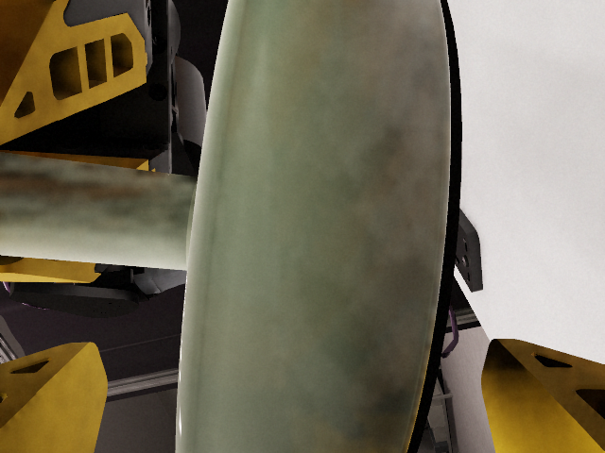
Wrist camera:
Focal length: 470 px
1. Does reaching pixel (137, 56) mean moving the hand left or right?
left
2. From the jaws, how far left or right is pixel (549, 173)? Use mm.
141 to the right
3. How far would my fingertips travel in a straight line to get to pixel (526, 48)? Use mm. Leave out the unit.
239
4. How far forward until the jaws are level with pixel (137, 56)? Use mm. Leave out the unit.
72
